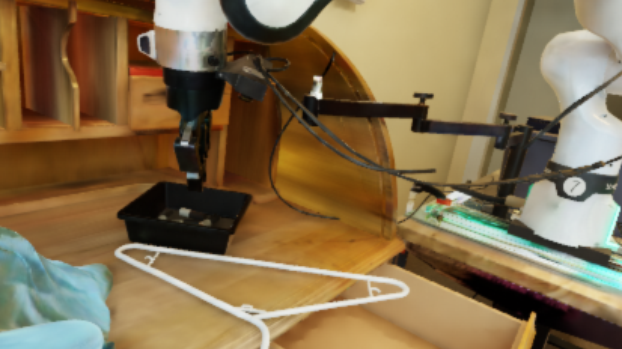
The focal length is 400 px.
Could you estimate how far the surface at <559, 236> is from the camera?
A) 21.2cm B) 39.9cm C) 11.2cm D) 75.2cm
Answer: D
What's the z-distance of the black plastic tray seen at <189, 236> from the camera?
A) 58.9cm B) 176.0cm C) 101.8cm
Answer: A
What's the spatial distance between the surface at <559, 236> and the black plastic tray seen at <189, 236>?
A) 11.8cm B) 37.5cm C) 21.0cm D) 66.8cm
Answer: D
